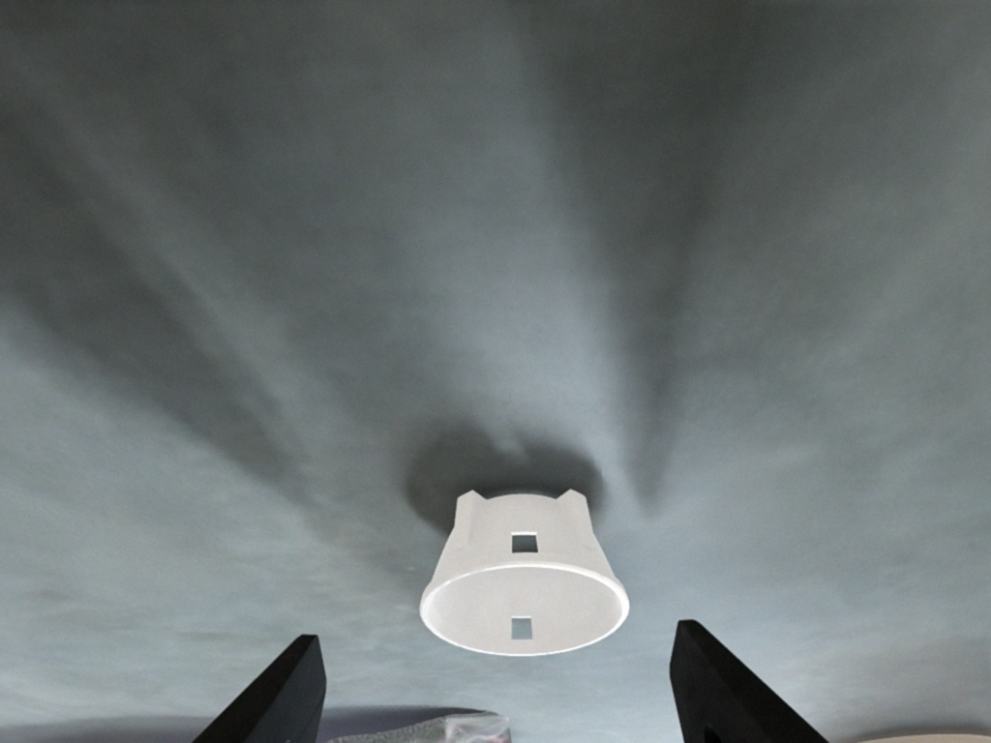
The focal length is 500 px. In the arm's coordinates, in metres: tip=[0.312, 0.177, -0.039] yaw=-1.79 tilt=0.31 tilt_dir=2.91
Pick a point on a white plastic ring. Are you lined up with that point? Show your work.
White plastic ring: at (569, 575)
Going straight down, the gripper lands at: (497, 533)
Gap right in the picture ≈ 0.016 m
Gap up in the picture ≈ -0.008 m
Picture right, in the arm's axes = (cos(yaw), sin(yaw)) = (cos(-1.79), sin(-1.79)) = (-0.217, -0.976)
Picture up, in the arm's axes = (-sin(yaw), cos(yaw)) = (0.976, -0.217)
Move = gap right * picture right + gap up * picture up = 0.016 * (-0.217, -0.976) + (-0.008) * (0.976, -0.217) = (-0.011, -0.014) m
New position = tip + move = (0.312, 0.177) + (-0.011, -0.014) = (0.301, 0.163) m
Distance to move = sqrt((-0.011)^2 + (-0.014)^2) = 0.018 m
Lined up (within 0.02 m)? 0.018 < 0.02, so yes
